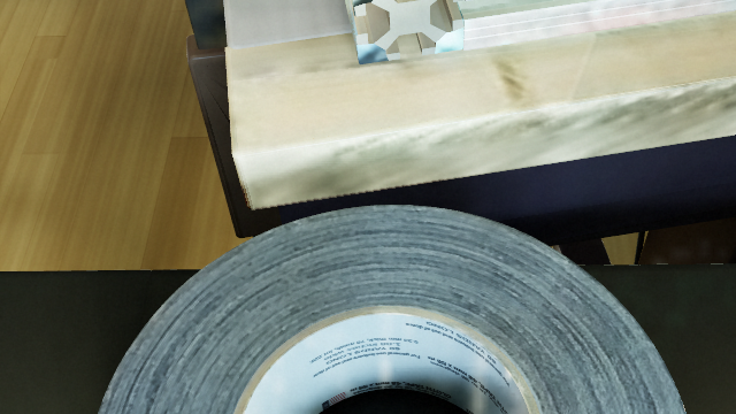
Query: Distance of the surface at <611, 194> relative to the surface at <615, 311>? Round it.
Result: 0.12 m
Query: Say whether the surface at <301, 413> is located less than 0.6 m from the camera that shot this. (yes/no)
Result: yes
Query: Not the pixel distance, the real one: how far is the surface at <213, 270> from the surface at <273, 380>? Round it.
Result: 0.04 m
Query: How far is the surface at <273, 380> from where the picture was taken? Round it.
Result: 0.25 m
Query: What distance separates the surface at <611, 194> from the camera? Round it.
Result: 0.35 m
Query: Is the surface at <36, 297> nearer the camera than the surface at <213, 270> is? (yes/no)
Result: no
